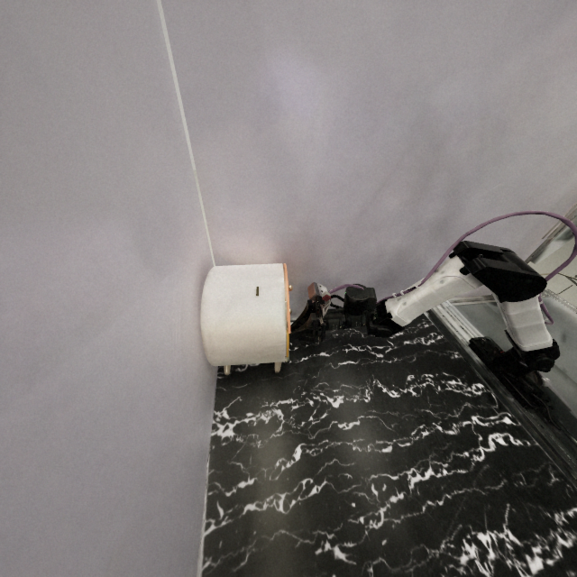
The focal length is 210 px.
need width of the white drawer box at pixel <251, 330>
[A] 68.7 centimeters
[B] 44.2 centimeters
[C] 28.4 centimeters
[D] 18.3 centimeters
D
